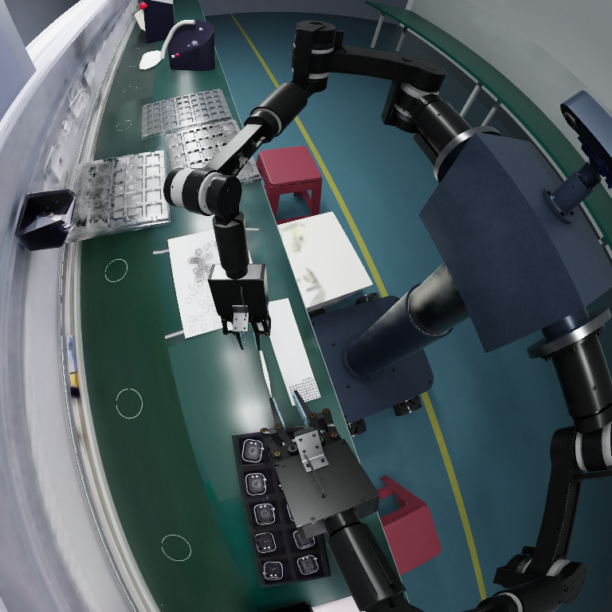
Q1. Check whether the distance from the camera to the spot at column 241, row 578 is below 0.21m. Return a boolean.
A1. false

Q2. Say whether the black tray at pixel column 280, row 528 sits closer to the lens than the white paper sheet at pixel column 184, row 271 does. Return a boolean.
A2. true

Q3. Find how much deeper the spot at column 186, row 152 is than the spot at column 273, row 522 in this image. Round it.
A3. 0.35m

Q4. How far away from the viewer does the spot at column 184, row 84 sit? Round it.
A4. 1.18m

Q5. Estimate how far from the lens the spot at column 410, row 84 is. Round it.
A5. 0.50m

